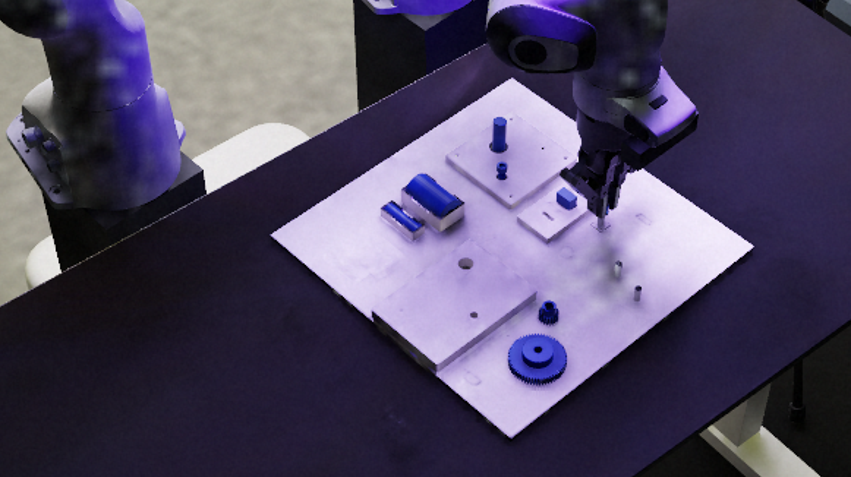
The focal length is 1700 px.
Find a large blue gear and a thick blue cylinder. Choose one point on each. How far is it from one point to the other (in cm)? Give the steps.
Large blue gear: pixel (545, 359), depth ≈ 177.2 cm
Thick blue cylinder: pixel (440, 201), depth ≈ 191.2 cm
Offset across the image ≈ 19.8 cm
Depth offset = 191.2 − 177.2 = 14.0 cm
Distance = √(offset across the image² + depth offset²) = √(19.8² + 14.0²) = 24.2 cm
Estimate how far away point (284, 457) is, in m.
1.720
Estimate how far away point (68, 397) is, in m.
1.771
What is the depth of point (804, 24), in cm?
218.2
